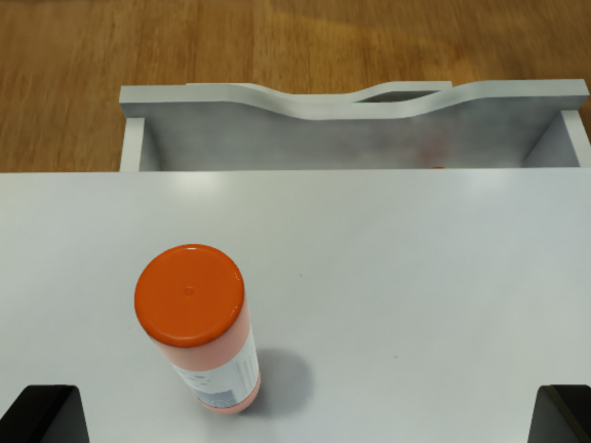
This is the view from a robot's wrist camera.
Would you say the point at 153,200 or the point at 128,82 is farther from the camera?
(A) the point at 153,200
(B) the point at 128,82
B

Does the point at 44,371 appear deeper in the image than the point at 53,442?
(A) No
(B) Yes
B

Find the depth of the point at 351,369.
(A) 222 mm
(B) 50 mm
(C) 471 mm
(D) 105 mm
A

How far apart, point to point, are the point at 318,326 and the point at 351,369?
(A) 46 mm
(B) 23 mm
B

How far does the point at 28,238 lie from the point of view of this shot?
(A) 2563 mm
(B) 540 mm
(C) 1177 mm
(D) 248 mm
D

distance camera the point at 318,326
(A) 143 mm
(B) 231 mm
B

